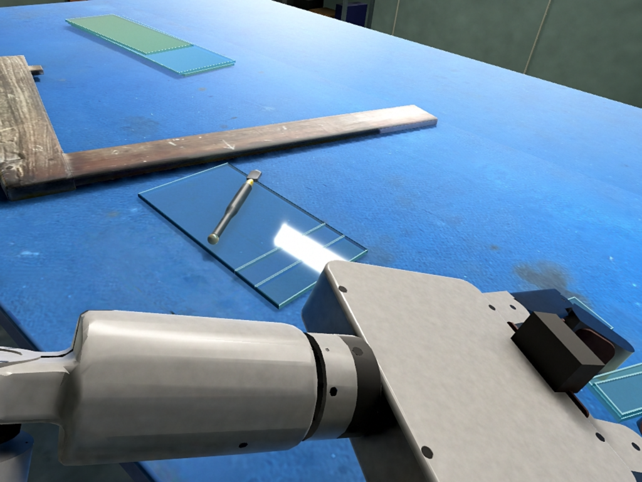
- What's the distance from my viewpoint to the point at (x=162, y=124) (centimeters)? Round it. Tell me briefly.
- Roughly 77 cm from the viewpoint.
- Give the depth of the clear glass strip seen at (x=285, y=290) relative to the camera. Answer in centimeters. Round it. Tell me briefly.
- Its depth is about 48 cm.
- Is the distance from the camera to the point at (x=589, y=474) smaller than the distance from the camera to the point at (x=43, y=393)?
- no
- how much further is the point at (x=55, y=236) than the point at (x=152, y=314) from the cam
Answer in centimeters. Round it. Tell me briefly.
- The point at (x=55, y=236) is farther by 33 cm.
- Can you tell if the point at (x=71, y=266) is more than 65 cm away from the camera?
- no
- Tell me how far into the scene the point at (x=504, y=284) sits, measured from the camera. Answer in centimeters. Round it. Tell me briefly.
- 53 cm.
